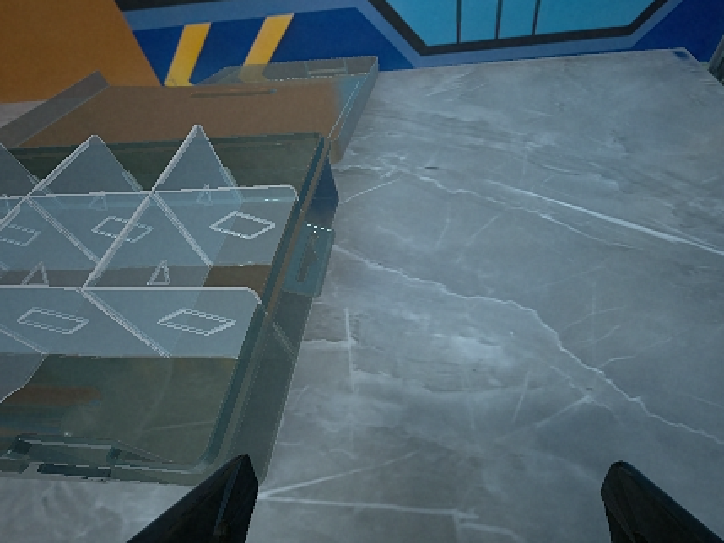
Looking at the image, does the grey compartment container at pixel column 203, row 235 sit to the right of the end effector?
no
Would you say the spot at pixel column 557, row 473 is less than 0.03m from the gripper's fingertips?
no
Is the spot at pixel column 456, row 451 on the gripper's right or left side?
right
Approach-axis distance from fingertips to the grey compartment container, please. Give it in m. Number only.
0.133
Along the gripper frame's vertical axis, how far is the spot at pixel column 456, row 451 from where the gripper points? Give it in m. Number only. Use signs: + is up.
-0.043
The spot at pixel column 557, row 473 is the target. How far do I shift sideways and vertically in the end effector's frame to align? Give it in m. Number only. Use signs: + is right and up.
0.054, -0.044
